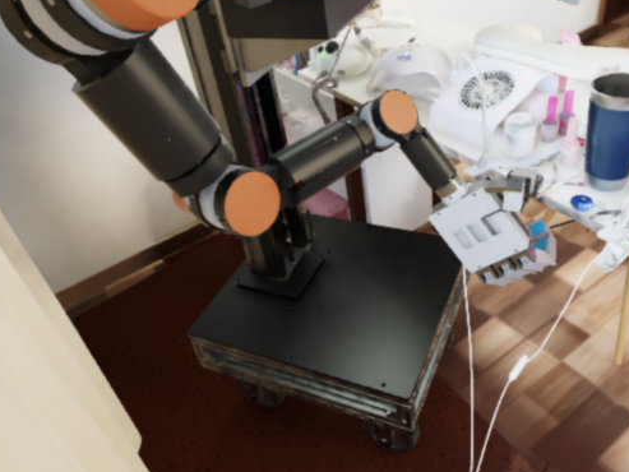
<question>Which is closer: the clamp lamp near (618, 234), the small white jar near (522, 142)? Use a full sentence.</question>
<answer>Between the clamp lamp near (618, 234) and the small white jar near (522, 142), the one that comes first in depth is the clamp lamp.</answer>
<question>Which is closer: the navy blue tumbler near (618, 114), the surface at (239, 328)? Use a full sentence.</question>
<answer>Between the navy blue tumbler near (618, 114) and the surface at (239, 328), the one that comes first in depth is the navy blue tumbler near (618, 114).</answer>
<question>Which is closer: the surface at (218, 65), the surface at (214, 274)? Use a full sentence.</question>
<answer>Between the surface at (218, 65) and the surface at (214, 274), the one that comes first in depth is the surface at (218, 65).</answer>
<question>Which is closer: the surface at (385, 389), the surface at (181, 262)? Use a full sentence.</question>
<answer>Between the surface at (385, 389) and the surface at (181, 262), the one that comes first in depth is the surface at (385, 389).</answer>
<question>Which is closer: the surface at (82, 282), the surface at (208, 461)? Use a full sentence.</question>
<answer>Between the surface at (82, 282) and the surface at (208, 461), the one that comes first in depth is the surface at (208, 461).</answer>
